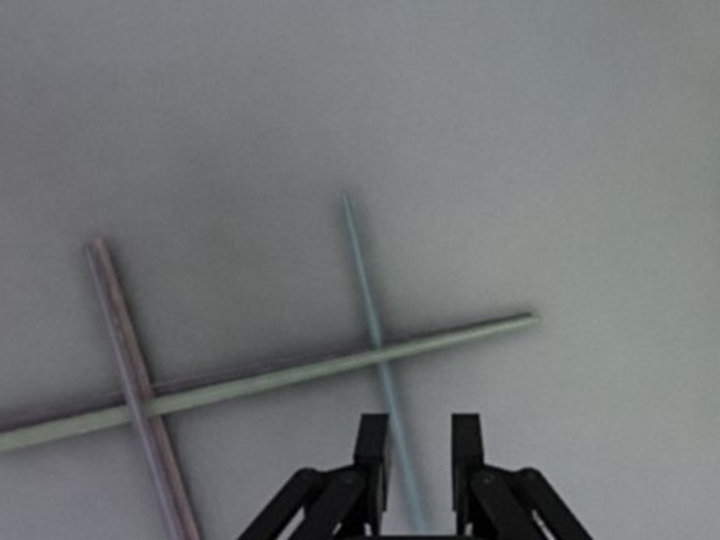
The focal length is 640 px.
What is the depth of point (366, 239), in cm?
27.5
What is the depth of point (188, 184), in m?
0.262
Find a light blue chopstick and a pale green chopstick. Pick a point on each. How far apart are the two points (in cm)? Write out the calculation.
Light blue chopstick: pixel (391, 389), depth ≈ 28.1 cm
Pale green chopstick: pixel (169, 405), depth ≈ 26.3 cm
Offset in the image plane ≈ 9.0 cm
Depth offset = 28.1 - 26.3 = 1.8 cm
Straight-line distance = sqrt(offset in the image plane^2 + depth offset^2) = sqrt(9.0^2 + 1.8^2) = 9.2 cm
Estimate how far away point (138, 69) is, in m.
0.250
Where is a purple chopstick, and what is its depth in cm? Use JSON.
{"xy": [116, 348], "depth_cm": 25.1}
